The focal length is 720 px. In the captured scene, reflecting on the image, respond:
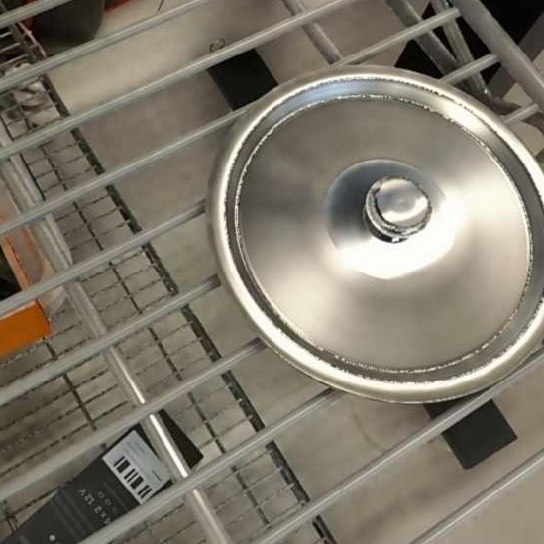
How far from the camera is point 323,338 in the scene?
0.603ft

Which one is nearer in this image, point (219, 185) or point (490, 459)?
point (219, 185)

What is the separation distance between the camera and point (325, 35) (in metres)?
0.225

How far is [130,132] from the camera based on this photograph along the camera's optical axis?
100.1cm

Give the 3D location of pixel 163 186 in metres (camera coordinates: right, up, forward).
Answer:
(-0.150, 0.117, 0.981)

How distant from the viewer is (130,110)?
1.013 meters

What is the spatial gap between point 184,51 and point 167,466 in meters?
0.974

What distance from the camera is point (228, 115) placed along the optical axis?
0.671ft

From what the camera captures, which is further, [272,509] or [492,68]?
[272,509]

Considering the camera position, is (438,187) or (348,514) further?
(348,514)

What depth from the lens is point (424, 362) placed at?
0.187 m

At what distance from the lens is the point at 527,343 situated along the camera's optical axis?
0.190 metres

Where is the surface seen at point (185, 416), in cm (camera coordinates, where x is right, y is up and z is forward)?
(-10.7, -17.7, 87.8)

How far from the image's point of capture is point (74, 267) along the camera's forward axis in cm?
18.0

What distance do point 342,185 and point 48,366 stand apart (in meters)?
0.090

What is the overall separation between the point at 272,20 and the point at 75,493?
789 mm

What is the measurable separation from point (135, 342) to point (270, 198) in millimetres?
733
